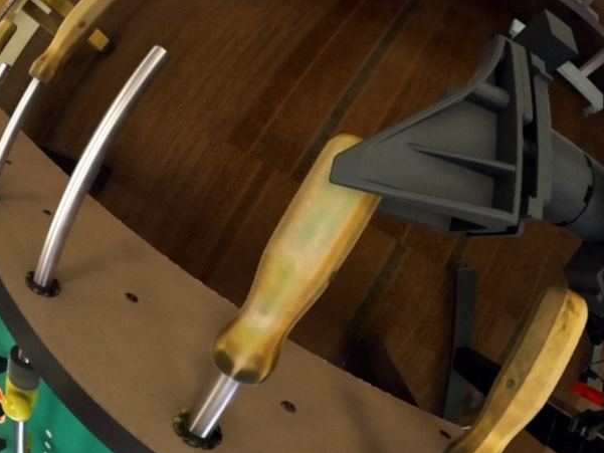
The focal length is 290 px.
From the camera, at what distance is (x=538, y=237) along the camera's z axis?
34.26 inches

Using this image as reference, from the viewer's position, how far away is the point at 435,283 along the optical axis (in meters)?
0.894

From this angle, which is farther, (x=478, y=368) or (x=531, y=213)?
(x=478, y=368)

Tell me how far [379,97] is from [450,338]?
0.901m

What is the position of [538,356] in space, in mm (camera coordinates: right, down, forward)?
(124, 66, 106)

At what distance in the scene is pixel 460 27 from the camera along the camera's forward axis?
0.992m

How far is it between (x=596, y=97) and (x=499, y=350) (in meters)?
1.271

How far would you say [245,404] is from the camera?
0.181 m

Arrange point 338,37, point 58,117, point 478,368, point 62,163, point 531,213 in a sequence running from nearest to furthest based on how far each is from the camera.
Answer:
1. point 531,213
2. point 478,368
3. point 62,163
4. point 338,37
5. point 58,117

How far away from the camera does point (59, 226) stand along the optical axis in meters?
0.143

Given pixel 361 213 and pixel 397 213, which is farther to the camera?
pixel 397 213

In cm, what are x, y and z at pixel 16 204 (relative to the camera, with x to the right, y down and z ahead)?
(-30.9, -2.9, 20.7)

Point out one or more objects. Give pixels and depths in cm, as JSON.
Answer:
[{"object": "stick", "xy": [542, 359], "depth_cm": 10.4}]

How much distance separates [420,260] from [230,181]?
0.704 m

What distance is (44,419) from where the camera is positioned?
0.692 ft

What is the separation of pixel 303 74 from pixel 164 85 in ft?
1.991

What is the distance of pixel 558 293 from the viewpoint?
114mm

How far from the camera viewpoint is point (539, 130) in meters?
0.101
